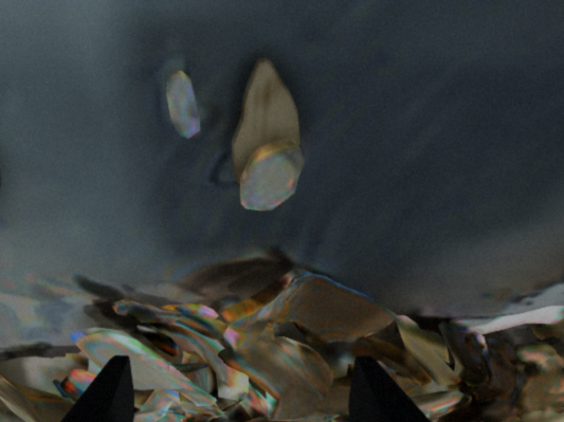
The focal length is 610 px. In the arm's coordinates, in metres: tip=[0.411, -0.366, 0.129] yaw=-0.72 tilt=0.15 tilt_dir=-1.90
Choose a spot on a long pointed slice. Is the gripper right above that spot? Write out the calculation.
Long pointed slice: pixel (265, 90)
Spot straight below the gripper: (225, 191)
Error right in the picture ≈ 0.008 m
Error up in the picture ≈ 0.031 m
Picture right, in the arm's axes = (cos(yaw), sin(yaw)) = (cos(-0.72), sin(-0.72)) = (0.752, -0.659)
Picture up, in the arm's axes = (-sin(yaw), cos(yaw)) = (0.659, 0.752)
Move = error right × picture right + error up × picture up = 0.008 × (0.752, -0.659) + 0.031 × (0.659, 0.752) = (0.026, 0.018) m
Goal = tip + move = (0.411, -0.366) + (0.026, 0.018) = (0.437, -0.348) m
Distance to move = √(0.026² + 0.018²) = 0.032 m
Lined up (within 0.02 m)? 0.032 ≥ 0.02, so no
